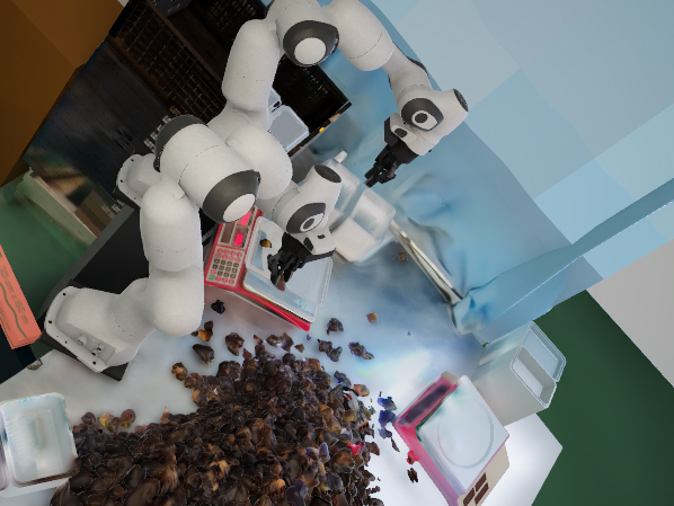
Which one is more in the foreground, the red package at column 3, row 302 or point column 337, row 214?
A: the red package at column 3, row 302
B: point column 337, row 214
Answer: A: the red package at column 3, row 302
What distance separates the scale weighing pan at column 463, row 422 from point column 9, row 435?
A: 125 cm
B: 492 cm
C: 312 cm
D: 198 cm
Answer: A: 125 cm
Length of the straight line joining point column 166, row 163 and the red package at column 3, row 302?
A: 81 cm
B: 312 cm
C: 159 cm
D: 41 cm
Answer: A: 81 cm
